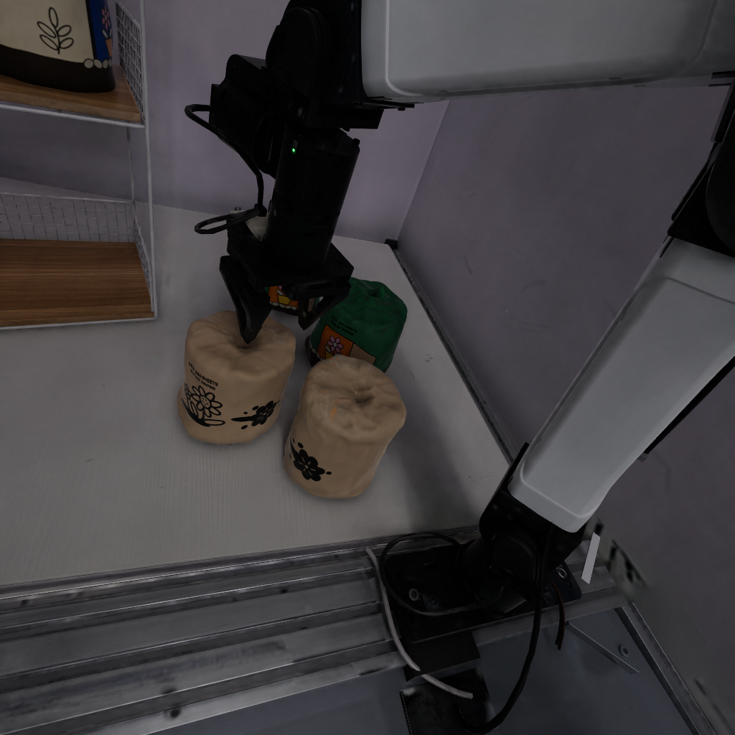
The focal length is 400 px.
What is the true 3D distance from the beige cylinder near (219, 407) to the shelf near (61, 282)? (in meters) A rough figure will do. Tell me briefly.
Roughly 0.34 m in a straight line.
What is the true 3D distance from pixel (350, 537) to pixel (485, 568)? (in meters) A rough figure will do. Tell me briefly.
Roughly 0.14 m in a straight line.
What is the true 3D distance from pixel (201, 646) to pixel (455, 362)? (in meters) A rough figure will do. Tell me briefly.
Roughly 0.57 m in a straight line.
What is the true 3D distance from pixel (507, 570) to pixel (308, 163)? (in meters) A rough figure will do. Tell me briefly.
Roughly 0.34 m in a straight line.
I'd like to know which is nearer the camera: pixel (201, 646) or the shelf near (61, 282). Answer in a sentence.
The closer one is pixel (201, 646).
